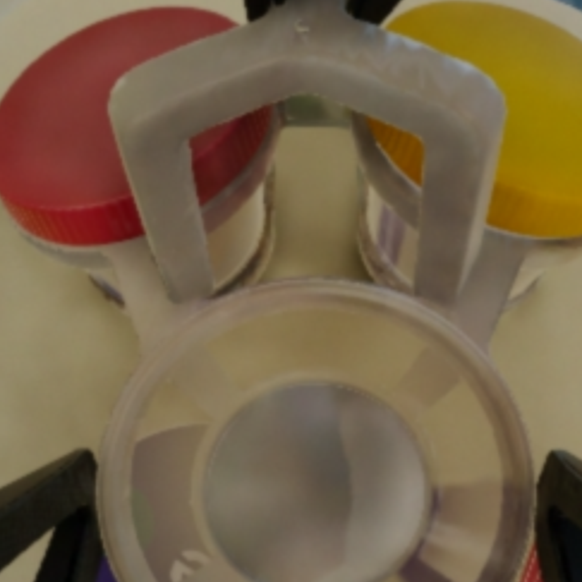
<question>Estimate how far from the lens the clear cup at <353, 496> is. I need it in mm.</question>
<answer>142mm</answer>
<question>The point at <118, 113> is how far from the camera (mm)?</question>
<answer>66mm</answer>
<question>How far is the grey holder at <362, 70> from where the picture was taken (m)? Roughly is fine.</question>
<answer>0.06m</answer>
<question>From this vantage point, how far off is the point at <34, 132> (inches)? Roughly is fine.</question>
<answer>5in</answer>
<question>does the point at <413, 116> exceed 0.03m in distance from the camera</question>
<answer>Yes</answer>
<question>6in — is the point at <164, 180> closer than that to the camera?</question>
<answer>Yes</answer>
